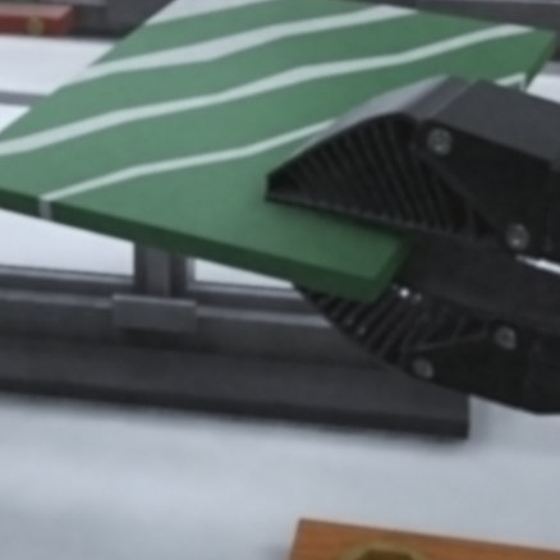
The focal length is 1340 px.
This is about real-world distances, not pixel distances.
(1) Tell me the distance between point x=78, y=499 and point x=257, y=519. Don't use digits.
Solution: Sixty-seven millimetres.
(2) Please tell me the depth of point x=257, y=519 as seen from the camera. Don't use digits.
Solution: Four hundred eighty-eight millimetres.
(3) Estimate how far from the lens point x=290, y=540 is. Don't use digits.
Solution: Four hundred seventy-seven millimetres.
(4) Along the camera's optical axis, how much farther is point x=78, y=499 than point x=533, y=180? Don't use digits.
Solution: Two hundred six millimetres.
